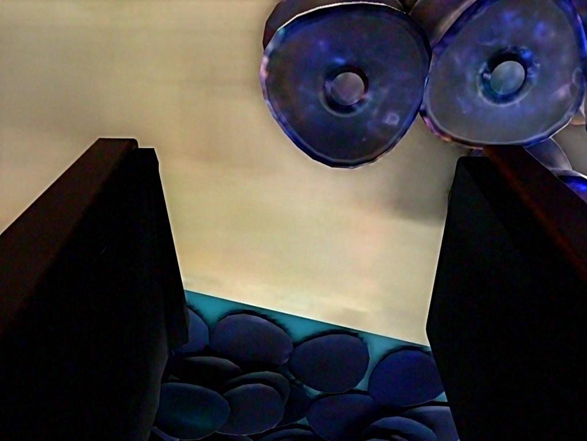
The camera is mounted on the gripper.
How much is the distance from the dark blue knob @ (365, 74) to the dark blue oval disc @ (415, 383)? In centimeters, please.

The segment joining the dark blue knob @ (365, 74) and the dark blue oval disc @ (415, 383) has a length of 8.7 cm.

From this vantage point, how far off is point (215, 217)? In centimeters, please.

Looking through the camera, point (215, 217) is about 10.8 cm away.

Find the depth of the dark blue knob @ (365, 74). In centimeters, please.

The dark blue knob @ (365, 74) sits 7.3 cm from the camera.

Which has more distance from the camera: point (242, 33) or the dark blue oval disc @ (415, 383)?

As for the dark blue oval disc @ (415, 383) and point (242, 33), the farther away is the dark blue oval disc @ (415, 383).

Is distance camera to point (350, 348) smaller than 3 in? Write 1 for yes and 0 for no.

0

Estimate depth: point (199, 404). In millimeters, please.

Point (199, 404) appears at a camera distance of 121 mm.

